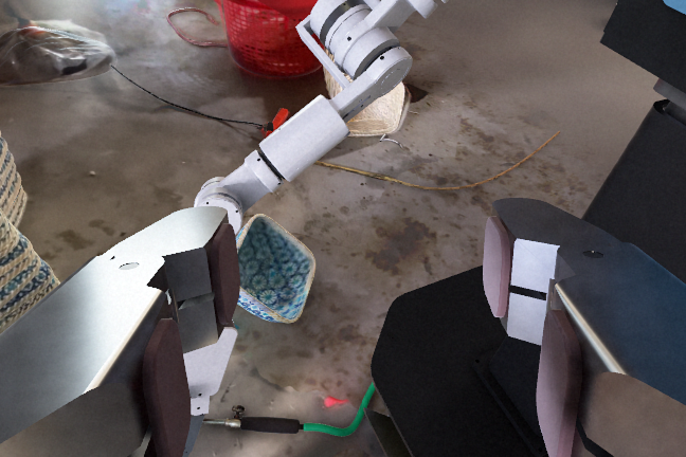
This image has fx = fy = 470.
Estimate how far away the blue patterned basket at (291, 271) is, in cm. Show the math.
Actual size ~ 24.0 cm
Edge pixels: (275, 222), (275, 322)
Size in pixels = 322 - 222 = 100 px
Distance = focal length * actual size / size in pixels = 470 * 24.0 / 100 = 112.8 cm
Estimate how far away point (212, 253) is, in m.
0.147
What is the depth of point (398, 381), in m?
0.790
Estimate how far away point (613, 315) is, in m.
0.093
